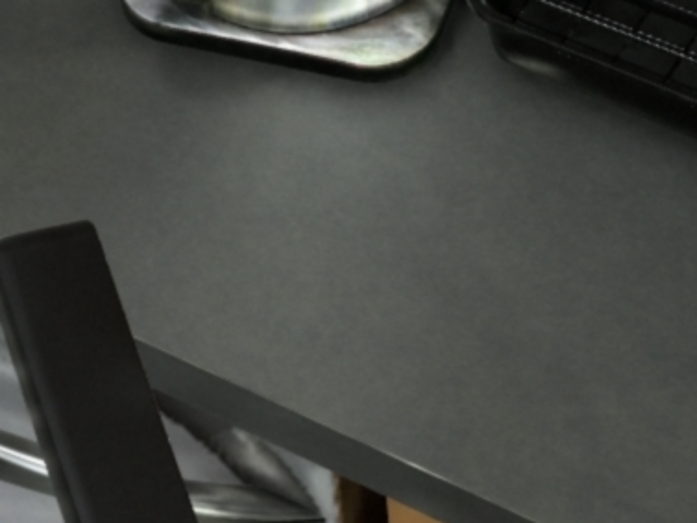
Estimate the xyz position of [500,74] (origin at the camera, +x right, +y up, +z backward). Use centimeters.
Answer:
(7.4, 9.1, -181.0)

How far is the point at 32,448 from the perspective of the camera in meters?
1.792

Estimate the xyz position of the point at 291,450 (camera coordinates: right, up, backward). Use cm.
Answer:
(-2.7, -8.8, -173.1)

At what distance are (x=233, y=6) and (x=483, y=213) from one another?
163 millimetres

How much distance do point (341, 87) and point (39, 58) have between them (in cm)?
15.2

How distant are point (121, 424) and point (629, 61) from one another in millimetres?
703

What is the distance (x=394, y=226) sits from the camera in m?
1.759

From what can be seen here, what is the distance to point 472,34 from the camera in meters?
1.826

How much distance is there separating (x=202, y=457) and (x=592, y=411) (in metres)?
0.208

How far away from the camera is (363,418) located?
5.561 ft

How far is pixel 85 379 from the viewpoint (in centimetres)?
111.8

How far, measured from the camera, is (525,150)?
1.781 meters

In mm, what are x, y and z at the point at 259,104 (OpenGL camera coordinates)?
(-43, 77, -1808)

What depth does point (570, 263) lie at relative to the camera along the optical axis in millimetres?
1740

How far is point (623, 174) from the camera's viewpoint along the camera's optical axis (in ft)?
5.805

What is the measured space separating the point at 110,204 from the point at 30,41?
4.42 inches

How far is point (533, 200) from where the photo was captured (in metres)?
1.763
